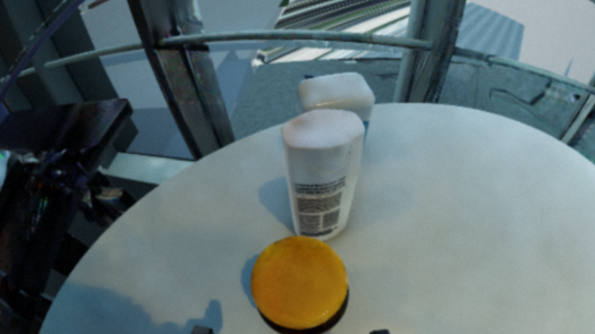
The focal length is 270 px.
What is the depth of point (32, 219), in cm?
24.2
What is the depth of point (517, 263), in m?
0.187
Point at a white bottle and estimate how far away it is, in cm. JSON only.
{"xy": [328, 220], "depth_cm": 19.3}
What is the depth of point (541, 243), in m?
0.195
